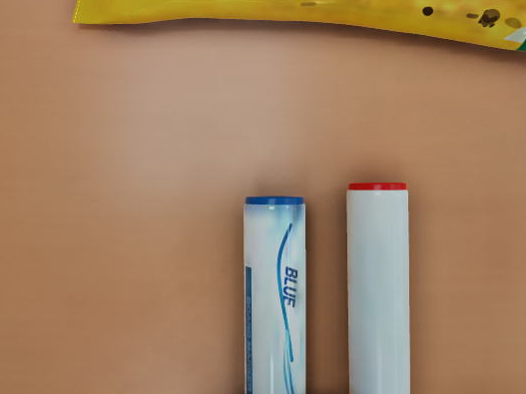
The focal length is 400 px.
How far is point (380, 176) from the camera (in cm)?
13.2
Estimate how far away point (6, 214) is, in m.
0.132
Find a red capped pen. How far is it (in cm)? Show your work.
Location: (389, 253)
Edges: (348, 321), (409, 320)
Span in pixels = √((409 - 348)² + (321 - 320)²) = 61 px
True span ≈ 1.7 cm
Distance = focal length · true span / span in pixels = 400 · 1.7 / 61 = 11.1 cm
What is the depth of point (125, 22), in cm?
12.8
